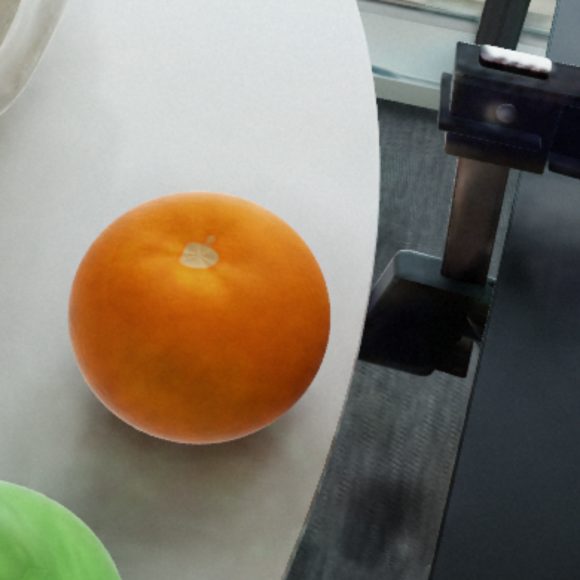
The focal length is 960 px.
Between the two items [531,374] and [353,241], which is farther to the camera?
[353,241]

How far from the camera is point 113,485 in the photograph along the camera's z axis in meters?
0.28

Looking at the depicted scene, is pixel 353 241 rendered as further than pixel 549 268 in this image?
Yes

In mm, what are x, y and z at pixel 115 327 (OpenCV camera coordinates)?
(-45, 10, 251)

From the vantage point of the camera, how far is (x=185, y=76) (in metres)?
0.39

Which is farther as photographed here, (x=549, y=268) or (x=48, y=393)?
(x=48, y=393)

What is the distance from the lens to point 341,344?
0.32 m

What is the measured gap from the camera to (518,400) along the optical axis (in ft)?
0.77

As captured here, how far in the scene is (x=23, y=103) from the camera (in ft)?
1.23

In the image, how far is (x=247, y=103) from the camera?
38.3 centimetres

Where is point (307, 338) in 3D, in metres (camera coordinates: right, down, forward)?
(0.005, 0.013, 0.261)

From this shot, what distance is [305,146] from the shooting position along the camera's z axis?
37.0cm

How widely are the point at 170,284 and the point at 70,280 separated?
85 mm

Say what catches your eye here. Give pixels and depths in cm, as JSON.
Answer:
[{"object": "orange fruit", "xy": [165, 304], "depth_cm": 24.8}]

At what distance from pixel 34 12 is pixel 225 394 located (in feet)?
0.50

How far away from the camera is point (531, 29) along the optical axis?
1591 millimetres

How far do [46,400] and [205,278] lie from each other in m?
0.08

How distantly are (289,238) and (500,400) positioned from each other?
75 millimetres
